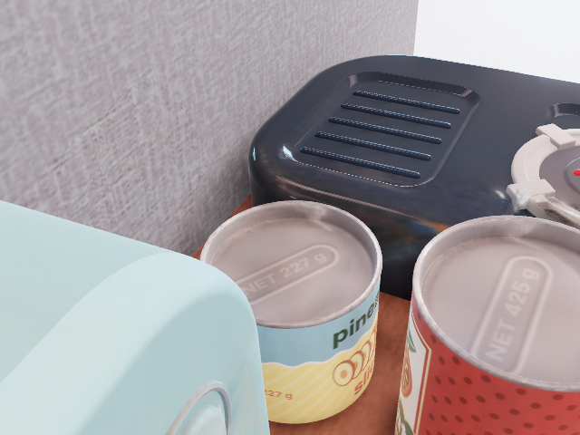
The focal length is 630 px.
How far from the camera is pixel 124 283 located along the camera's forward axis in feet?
0.270

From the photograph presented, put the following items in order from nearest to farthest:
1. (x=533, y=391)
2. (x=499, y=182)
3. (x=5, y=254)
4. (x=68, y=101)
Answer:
1. (x=5, y=254)
2. (x=533, y=391)
3. (x=68, y=101)
4. (x=499, y=182)

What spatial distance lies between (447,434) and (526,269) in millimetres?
55

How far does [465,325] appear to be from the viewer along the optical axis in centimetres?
17.4

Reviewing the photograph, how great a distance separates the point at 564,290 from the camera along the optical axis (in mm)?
183

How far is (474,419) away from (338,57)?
311mm

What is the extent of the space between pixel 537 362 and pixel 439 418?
0.033m

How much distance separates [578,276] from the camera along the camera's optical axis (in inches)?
7.37

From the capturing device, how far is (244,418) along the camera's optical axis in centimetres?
11.4

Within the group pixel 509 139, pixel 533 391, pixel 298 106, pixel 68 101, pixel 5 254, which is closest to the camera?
pixel 5 254

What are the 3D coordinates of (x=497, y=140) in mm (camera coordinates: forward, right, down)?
(300, 99, -37)

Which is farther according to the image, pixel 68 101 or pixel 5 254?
pixel 68 101

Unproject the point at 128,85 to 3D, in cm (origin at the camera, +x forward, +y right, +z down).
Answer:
(24.8, -6.4, -5.2)

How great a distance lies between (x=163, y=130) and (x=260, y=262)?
83mm

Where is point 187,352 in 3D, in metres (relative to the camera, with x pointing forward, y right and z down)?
(0.086, -0.014, 0.019)

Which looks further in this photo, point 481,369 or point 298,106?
point 298,106

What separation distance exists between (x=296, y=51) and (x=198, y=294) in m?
0.306

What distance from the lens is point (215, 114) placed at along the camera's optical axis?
1.020ft

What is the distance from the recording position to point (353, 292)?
0.722 ft

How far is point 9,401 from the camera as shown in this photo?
6.7cm

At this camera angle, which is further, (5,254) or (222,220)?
(222,220)

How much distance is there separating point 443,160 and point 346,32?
0.177 metres

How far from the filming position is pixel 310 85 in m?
0.350
